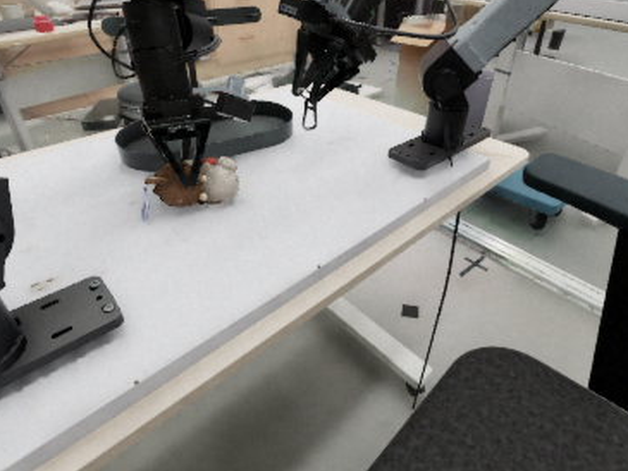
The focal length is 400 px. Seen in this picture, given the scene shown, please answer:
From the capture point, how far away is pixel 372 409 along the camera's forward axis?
978 millimetres

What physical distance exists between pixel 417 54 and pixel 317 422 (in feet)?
6.234

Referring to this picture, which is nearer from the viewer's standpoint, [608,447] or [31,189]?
[608,447]

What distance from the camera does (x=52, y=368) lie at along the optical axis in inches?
13.19

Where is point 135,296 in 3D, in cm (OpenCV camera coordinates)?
(-17.4, 5.8, 39.7)

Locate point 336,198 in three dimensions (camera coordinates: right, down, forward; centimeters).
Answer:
(3.1, -5.2, 53.9)

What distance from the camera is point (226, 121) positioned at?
74.7 cm

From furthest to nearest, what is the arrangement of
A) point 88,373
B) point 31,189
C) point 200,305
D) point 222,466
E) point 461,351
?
point 461,351 → point 222,466 → point 31,189 → point 200,305 → point 88,373

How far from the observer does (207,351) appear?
14.34 inches

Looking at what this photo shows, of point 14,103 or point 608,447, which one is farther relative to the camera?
point 14,103

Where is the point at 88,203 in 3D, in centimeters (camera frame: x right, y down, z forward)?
(-29.5, -4.4, 52.7)

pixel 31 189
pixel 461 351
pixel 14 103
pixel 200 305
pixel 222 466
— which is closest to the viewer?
pixel 200 305

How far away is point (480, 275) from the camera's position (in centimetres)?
134.0

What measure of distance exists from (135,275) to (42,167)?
0.326 m

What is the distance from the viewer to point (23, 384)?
324 millimetres

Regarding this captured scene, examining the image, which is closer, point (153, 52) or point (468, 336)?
point (153, 52)

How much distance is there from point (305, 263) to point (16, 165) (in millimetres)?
495

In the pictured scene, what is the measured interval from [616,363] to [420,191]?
33.9cm

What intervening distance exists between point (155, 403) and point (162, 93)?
0.323 m

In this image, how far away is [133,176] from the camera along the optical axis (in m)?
0.585

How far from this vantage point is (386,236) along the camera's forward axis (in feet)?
1.651

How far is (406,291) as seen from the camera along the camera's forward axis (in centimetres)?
128.5

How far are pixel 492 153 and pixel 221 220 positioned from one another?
486mm
